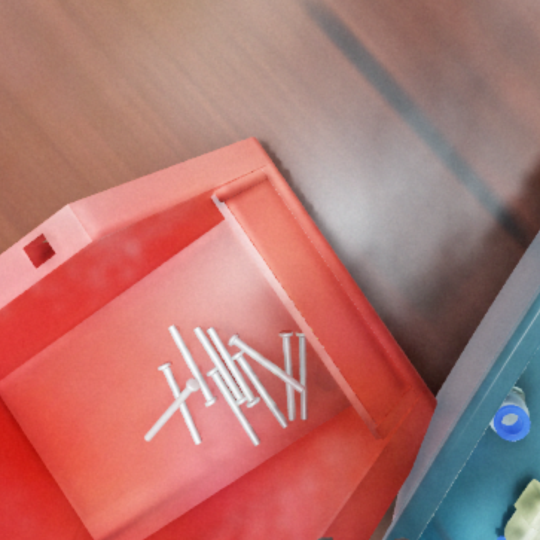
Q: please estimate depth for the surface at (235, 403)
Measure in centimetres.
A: 18.9
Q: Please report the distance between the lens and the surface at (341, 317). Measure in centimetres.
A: 15.8
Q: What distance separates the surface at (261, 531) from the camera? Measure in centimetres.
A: 15.1
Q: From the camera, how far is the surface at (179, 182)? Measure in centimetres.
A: 14.2
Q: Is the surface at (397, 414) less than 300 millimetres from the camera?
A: Yep.
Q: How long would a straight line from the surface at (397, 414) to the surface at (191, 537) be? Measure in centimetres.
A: 8.1
